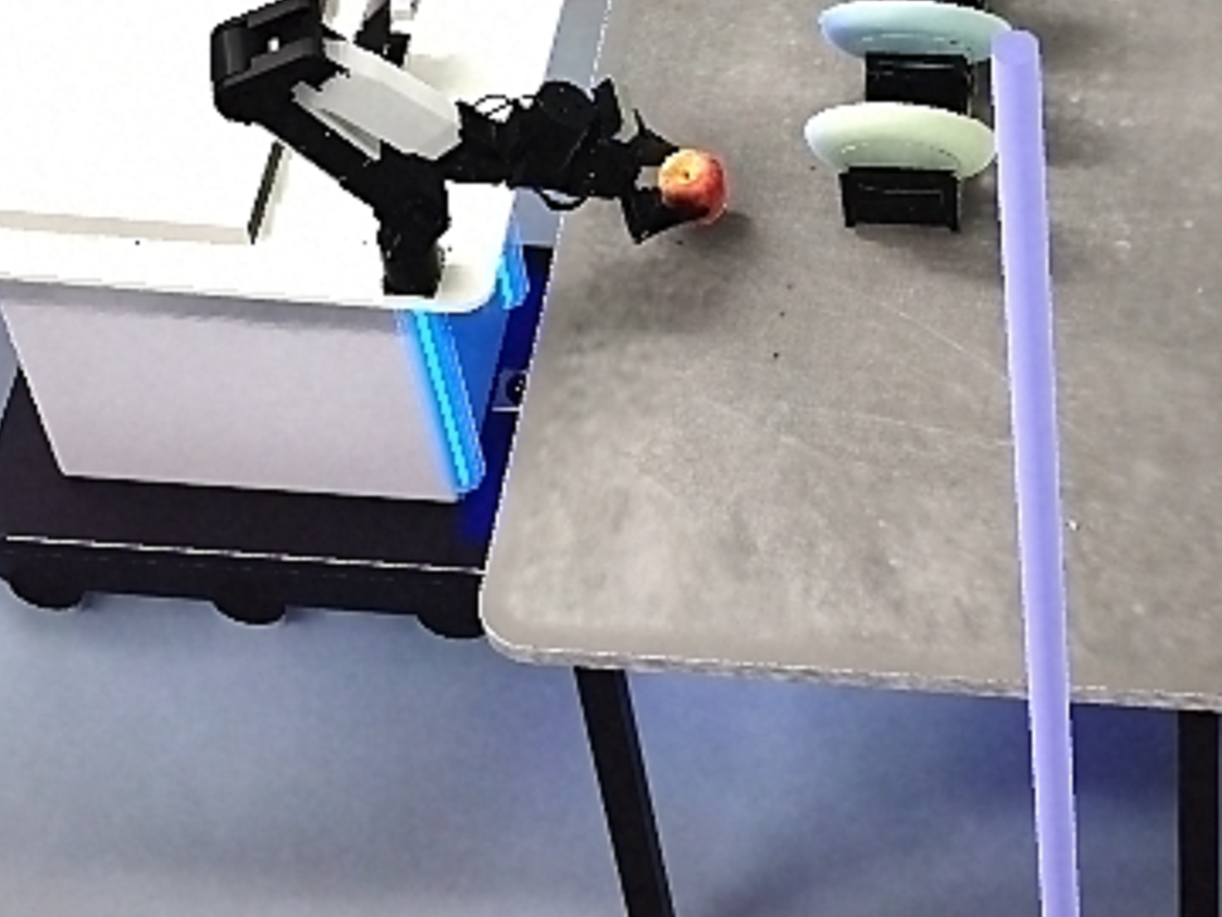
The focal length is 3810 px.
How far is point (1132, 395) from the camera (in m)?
3.71
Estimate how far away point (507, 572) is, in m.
3.63
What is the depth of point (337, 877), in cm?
429.9
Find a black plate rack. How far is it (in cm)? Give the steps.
Location: (908, 202)
Edges: (841, 195), (963, 199)
Size in pixels = √((963 − 841)² + (199 − 195)²) = 122 px
Physical size ≈ 12.3 cm
Distance from the camera = focal length × physical size / size in pixels = 3810 × 12.3 / 122 = 384.1 cm
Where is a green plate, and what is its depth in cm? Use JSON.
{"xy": [877, 144], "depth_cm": 376.5}
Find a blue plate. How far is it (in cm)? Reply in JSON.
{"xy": [887, 25], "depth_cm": 383.6}
